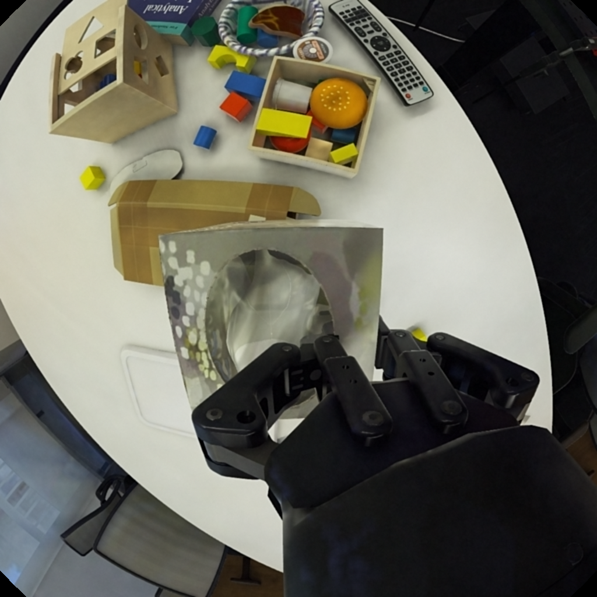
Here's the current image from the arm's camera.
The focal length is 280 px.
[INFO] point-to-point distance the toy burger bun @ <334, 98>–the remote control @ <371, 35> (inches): 5.6
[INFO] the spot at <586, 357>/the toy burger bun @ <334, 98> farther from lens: spot at <586, 357>
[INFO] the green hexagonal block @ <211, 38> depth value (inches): 10.5
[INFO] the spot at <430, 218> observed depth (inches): 14.1
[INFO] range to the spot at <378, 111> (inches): 12.4
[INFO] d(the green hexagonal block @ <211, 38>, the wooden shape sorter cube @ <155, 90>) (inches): 4.9
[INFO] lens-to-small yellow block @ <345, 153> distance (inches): 11.2
